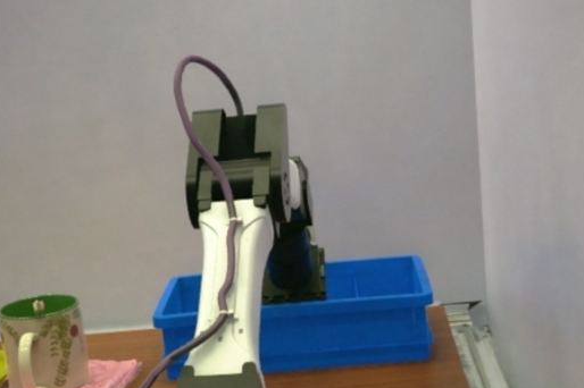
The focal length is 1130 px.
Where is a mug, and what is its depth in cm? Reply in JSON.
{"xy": [36, 347], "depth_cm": 137.6}
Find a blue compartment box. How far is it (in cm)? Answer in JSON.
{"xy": [373, 293], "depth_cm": 157.9}
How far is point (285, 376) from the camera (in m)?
1.41
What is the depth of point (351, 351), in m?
1.41
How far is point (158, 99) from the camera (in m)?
1.62
